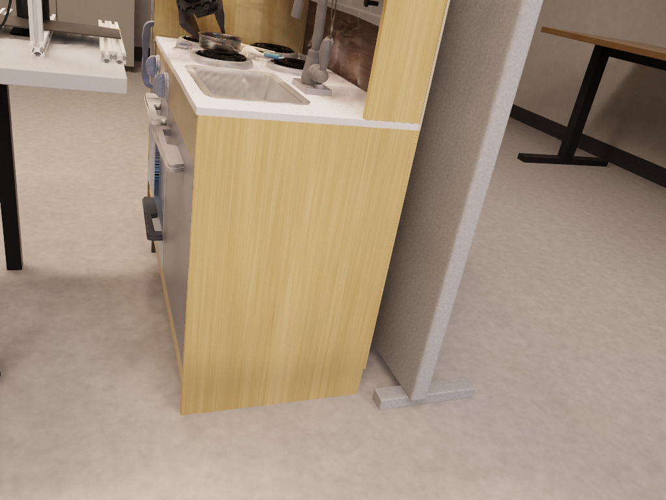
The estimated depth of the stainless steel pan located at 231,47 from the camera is 118.6 cm.
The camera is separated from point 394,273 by 127.9 cm.
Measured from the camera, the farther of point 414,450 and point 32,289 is point 32,289.
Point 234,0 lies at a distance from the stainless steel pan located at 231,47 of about 33.6 cm.
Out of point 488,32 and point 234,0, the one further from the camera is point 234,0.
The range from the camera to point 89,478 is 96.2 cm.
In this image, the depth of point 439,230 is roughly 110.6 cm.
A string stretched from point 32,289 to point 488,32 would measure 119.7 cm.
